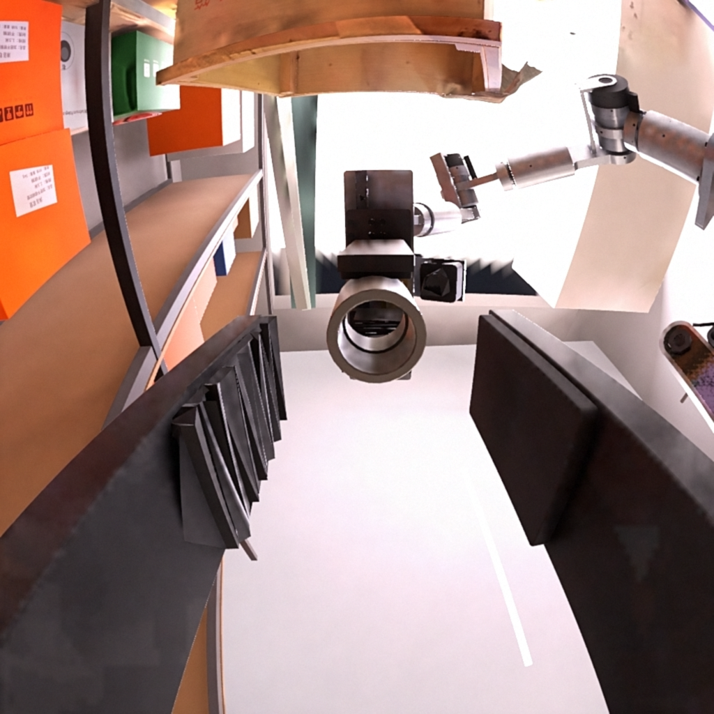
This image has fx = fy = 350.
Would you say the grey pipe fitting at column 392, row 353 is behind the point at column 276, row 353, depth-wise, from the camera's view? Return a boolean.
True
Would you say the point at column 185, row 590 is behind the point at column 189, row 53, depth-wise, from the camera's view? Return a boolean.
False
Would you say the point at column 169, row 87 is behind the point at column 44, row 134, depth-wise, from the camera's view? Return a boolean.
True
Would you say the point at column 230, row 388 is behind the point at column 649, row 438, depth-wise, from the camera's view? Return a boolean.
True
